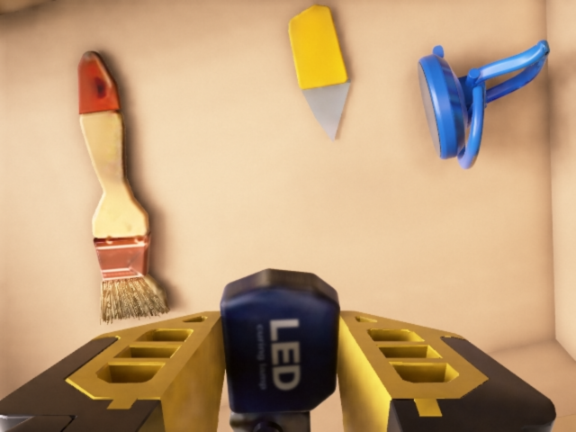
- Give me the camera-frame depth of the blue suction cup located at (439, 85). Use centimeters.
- 23.4 cm.
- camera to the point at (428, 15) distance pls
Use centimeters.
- 27.1 cm.
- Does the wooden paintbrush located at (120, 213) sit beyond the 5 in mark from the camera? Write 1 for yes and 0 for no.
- 1
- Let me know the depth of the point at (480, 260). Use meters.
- 0.329 m.
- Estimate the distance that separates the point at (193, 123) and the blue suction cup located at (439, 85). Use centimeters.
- 14.3 cm.
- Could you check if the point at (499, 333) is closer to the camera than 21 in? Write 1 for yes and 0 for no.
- 1
